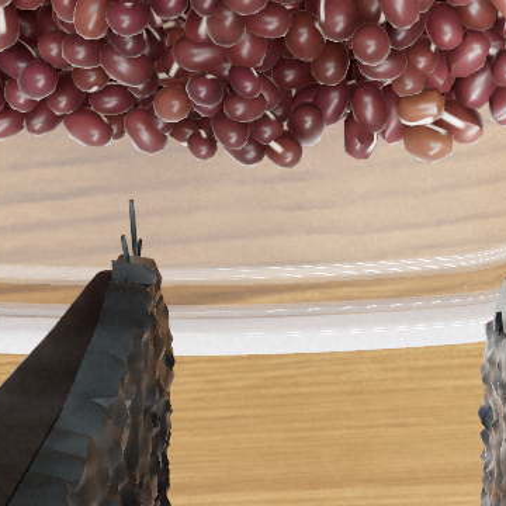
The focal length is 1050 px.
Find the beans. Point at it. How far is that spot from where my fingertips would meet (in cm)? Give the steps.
Where the fingertips would meet: at (332, 314), depth ≈ 11.3 cm
Beans: at (283, 149), depth ≈ 17.8 cm
Forward = object depth - fingertip depth = 17.8 - 11.3 = 6.5 cm
Right of the fingertips ≈ -1.0 cm
Down from the fingertips ≈ -2.4 cm
Total distance = sqrt(forward^2 + right^2 + down^2) = sqrt(6.5^2 + (-1.0)^2 + (-2.4)^2) = 7.0 cm
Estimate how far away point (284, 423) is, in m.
0.320
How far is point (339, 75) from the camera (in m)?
0.173
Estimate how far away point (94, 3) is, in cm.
16.3
